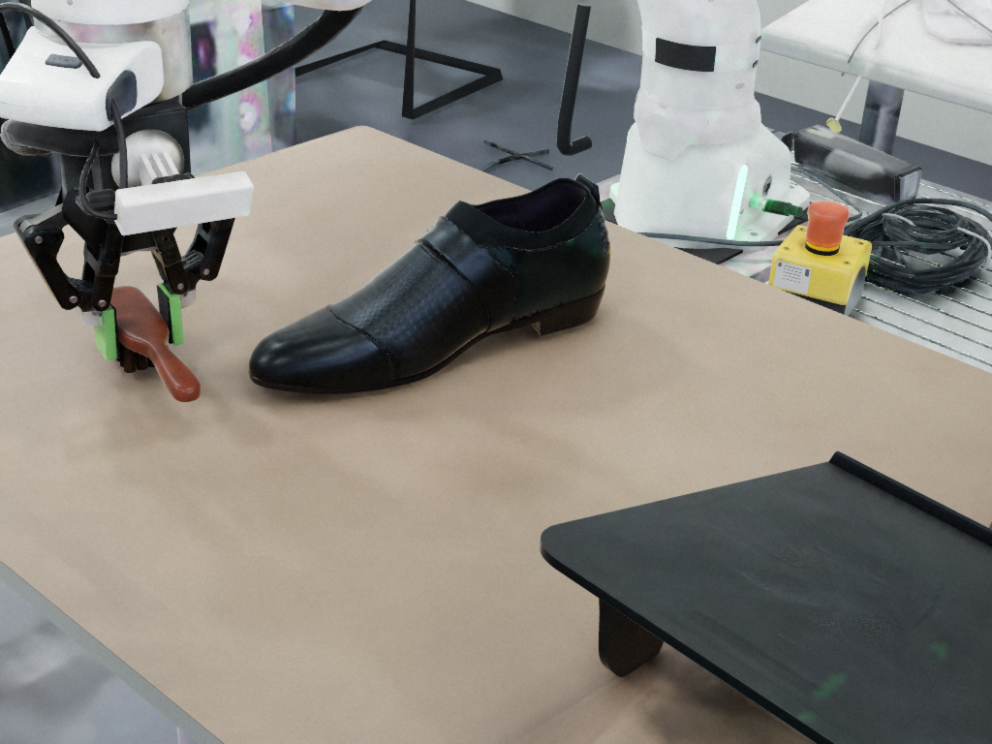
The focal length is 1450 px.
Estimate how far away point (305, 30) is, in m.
0.935
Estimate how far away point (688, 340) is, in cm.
102.8
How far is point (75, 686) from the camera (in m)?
1.966
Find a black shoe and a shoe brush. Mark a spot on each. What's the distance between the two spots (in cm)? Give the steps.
Black shoe: at (387, 341), depth ≈ 93.0 cm
Shoe brush: at (147, 331), depth ≈ 92.6 cm
Gap across the image ≈ 15.4 cm
Depth gap = 93.0 - 92.6 = 0.4 cm
Total distance = sqrt(gap across the image^2 + depth gap^2) = sqrt(15.4^2 + 0.4^2) = 15.4 cm
